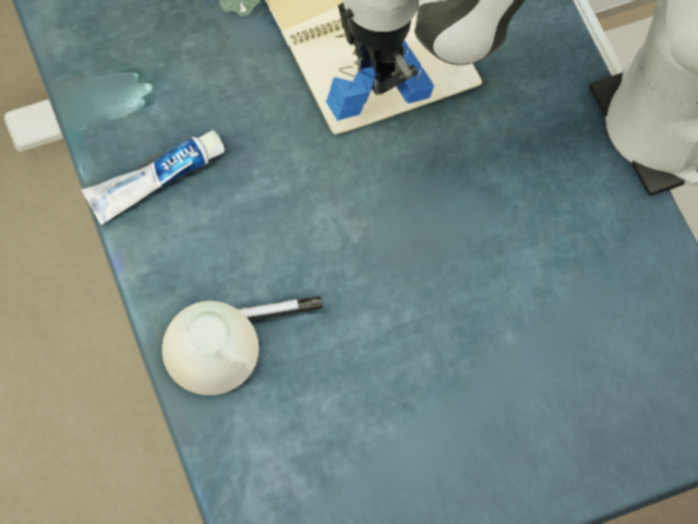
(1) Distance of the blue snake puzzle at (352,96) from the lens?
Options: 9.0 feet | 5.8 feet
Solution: 9.0 feet
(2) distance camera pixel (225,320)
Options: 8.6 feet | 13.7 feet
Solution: 8.6 feet
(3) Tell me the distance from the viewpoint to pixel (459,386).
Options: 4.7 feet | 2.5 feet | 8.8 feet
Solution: 8.8 feet
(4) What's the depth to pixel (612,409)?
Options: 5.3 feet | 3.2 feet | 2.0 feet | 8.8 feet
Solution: 8.8 feet
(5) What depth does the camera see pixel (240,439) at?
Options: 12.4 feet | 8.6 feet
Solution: 8.6 feet
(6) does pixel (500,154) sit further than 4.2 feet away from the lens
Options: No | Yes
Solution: Yes
